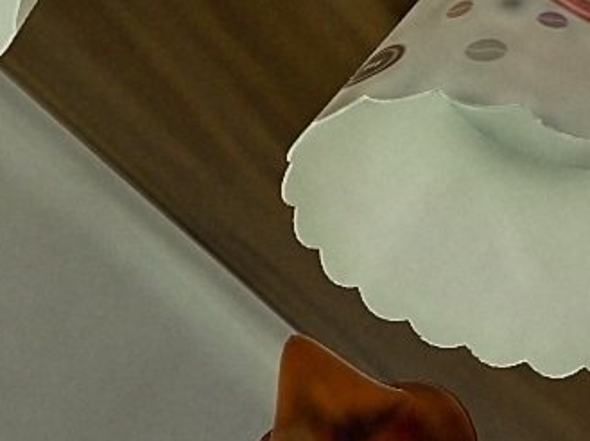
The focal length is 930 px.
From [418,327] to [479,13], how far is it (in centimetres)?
5.7

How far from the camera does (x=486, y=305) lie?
15.7 cm

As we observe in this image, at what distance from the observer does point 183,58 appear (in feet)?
0.656

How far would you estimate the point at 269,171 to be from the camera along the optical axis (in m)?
0.219

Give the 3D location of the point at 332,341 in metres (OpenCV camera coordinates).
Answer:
(0.011, 0.036, 0.275)

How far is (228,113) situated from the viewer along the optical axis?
0.683 ft

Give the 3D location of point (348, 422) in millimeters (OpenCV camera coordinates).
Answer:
(6, 23, 103)

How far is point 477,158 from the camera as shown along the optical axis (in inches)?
6.61

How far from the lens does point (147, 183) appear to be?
248mm

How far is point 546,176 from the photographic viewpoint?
0.547ft

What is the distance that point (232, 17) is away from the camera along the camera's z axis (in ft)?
0.600

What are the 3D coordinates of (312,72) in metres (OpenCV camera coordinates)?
(0.004, -0.029, 0.185)

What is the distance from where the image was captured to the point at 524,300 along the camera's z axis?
15.5 cm
